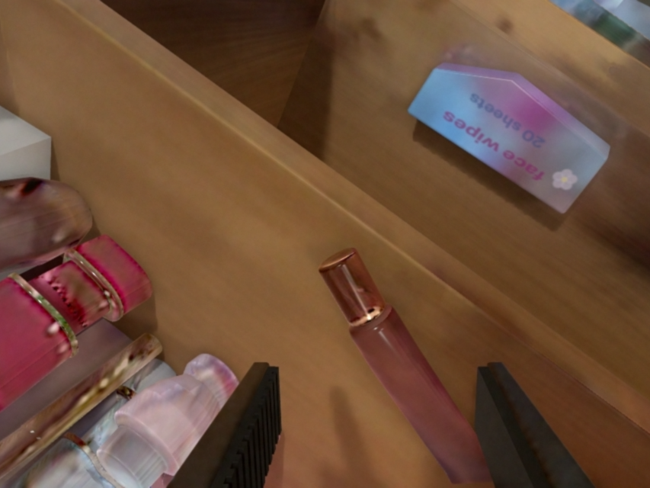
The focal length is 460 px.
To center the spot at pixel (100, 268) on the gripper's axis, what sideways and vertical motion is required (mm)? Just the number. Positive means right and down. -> -131, -13
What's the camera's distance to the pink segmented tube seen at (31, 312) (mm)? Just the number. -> 193
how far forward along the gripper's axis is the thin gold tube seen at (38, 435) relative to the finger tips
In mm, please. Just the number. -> 59
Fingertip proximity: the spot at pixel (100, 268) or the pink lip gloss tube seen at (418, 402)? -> pink lip gloss tube seen at (418, 402)
